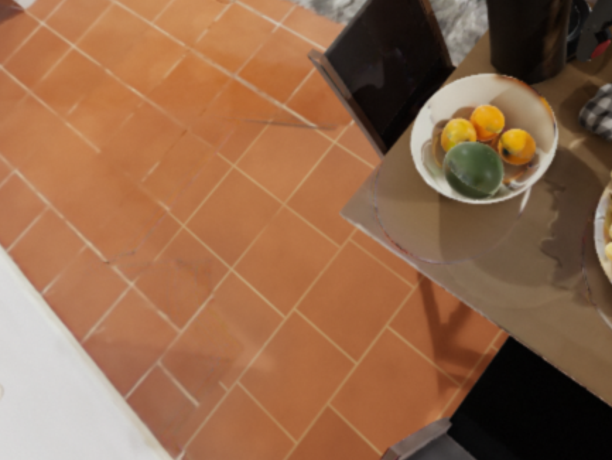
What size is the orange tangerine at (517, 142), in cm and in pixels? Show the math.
Actual span ≈ 6.2 cm
Endpoints: (517, 128), (517, 164)
Span in the image = 164 - 128 = 36 px
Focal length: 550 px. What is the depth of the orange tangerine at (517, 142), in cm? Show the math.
Distance = focal length × actual span / span in the image = 550 × 6.2 / 36 = 94.7 cm
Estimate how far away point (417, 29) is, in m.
1.28
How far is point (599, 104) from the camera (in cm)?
96.6
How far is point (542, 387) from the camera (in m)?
1.10
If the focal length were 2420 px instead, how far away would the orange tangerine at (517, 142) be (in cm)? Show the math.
Distance = focal length × actual span / span in the image = 2420 × 6.2 / 36 = 416.8 cm
